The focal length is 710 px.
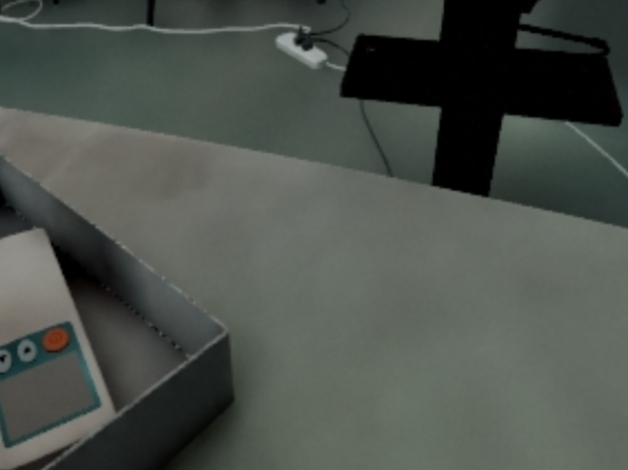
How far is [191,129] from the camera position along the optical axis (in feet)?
6.17

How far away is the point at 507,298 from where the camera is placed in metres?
0.45

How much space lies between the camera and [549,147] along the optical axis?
5.995 feet

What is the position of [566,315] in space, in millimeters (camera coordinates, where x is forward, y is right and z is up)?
(441, 148, -44)

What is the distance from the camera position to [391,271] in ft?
1.52

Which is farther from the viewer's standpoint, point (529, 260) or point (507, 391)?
point (529, 260)

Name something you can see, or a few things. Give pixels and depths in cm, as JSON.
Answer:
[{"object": "white remote control", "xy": [23, 411], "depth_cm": 35.6}]

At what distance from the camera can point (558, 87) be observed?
1.881 feet

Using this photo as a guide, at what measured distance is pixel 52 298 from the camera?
40.9 centimetres

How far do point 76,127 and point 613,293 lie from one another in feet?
1.38

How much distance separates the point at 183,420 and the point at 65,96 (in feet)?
6.07

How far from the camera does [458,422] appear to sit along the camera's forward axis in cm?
38.8

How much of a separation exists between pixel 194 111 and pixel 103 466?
1703 mm

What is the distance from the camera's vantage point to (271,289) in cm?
45.2

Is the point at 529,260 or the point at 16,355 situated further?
the point at 529,260

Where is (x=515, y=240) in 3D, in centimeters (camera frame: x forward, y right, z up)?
(48.7, 13.4, 0.0)

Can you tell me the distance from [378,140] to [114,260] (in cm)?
148.6
